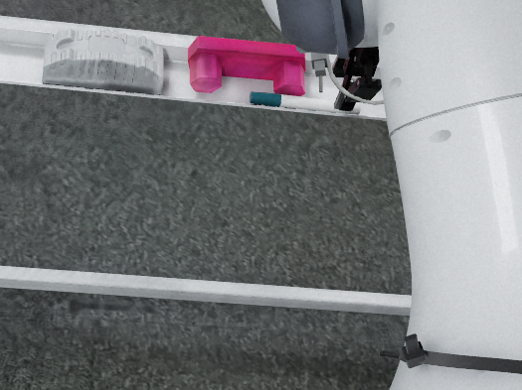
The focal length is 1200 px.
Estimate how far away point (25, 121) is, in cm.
230.0
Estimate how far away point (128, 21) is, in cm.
257.2
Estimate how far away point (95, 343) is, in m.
1.96
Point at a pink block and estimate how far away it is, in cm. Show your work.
Pixel: (207, 79)
Opposite edges: (188, 63), (305, 67)
Apparent size = √((305 - 188)² + (67 - 63)²) = 117 px
Real size ≈ 14.2 cm
Distance from the camera = focal length · real size / apparent size = 1200 · 14.2 / 117 = 145.6 cm
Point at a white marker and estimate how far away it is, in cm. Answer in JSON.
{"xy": [305, 103], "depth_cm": 143.5}
